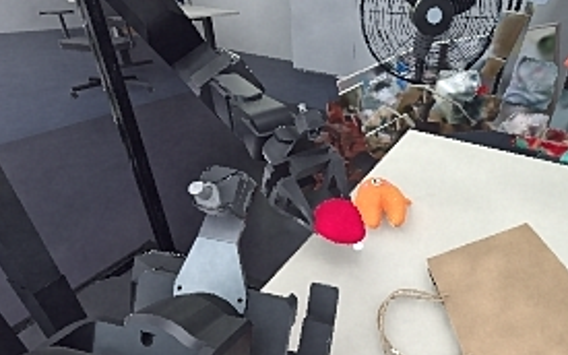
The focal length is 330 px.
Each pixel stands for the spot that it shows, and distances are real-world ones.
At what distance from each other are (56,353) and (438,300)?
0.358 m

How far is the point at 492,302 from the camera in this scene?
329 mm

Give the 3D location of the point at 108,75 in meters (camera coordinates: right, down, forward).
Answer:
(-0.457, -0.297, 1.131)

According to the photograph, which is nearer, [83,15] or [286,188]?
[286,188]

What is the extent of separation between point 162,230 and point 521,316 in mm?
1316

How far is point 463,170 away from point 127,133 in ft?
3.387

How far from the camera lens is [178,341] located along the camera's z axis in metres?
0.174

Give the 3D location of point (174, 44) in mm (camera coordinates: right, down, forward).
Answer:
(-179, -251, 698)

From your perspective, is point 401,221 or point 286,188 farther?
point 401,221

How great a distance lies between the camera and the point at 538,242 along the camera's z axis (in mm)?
348

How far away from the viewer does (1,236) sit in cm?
69.2

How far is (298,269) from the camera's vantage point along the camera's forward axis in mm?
467

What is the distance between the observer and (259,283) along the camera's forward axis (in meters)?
1.298

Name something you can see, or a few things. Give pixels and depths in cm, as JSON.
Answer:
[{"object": "orange plush toy", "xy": [370, 197], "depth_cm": 52.8}, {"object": "brown paper bag", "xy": [531, 349], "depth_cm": 27.4}, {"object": "red plush toy", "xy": [339, 223], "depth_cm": 40.0}]

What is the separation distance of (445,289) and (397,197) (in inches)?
7.13

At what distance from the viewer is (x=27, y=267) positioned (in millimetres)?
736

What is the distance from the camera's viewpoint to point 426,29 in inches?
51.53
